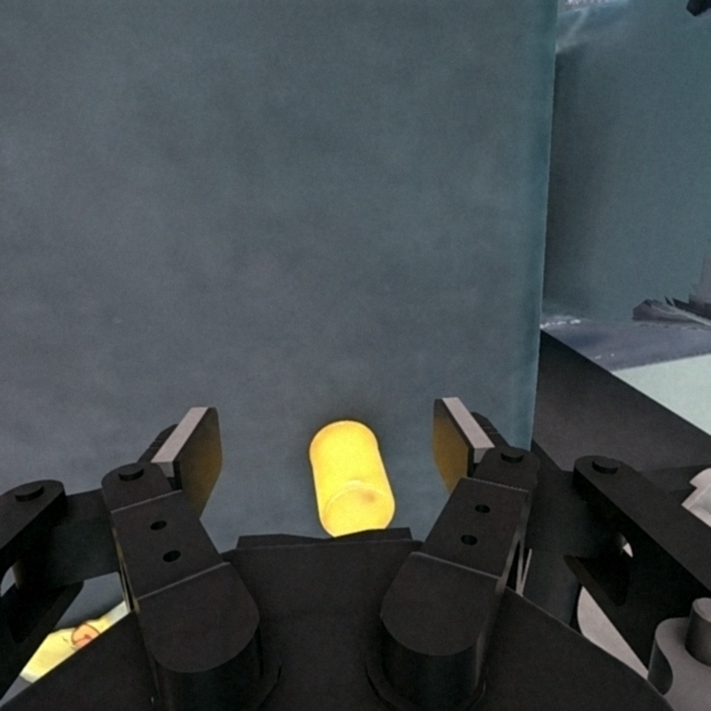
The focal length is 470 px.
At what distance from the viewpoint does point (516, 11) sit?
194 millimetres

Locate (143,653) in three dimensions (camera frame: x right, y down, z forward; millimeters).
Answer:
(-27, 39, 61)

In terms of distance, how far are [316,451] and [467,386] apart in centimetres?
8.8

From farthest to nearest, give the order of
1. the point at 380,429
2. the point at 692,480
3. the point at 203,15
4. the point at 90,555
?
the point at 692,480, the point at 380,429, the point at 203,15, the point at 90,555

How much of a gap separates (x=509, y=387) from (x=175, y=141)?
20.2 cm

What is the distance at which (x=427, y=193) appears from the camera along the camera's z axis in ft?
0.706

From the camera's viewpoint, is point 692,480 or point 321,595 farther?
point 692,480

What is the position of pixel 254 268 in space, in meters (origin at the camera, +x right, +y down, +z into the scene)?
(-0.046, -0.040, 0.216)

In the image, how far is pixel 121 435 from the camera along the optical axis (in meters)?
0.237

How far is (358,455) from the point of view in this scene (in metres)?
0.225

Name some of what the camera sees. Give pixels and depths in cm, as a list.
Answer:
- yellow cup (346, 498): 20.8 cm

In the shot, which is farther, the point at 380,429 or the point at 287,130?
the point at 380,429

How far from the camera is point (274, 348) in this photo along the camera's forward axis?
0.760ft

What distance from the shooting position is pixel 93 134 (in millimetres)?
187

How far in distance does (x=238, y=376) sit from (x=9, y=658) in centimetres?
15.8

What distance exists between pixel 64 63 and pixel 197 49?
49mm

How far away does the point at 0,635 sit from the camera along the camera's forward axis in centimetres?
8.0

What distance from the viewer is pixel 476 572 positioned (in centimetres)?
6.3
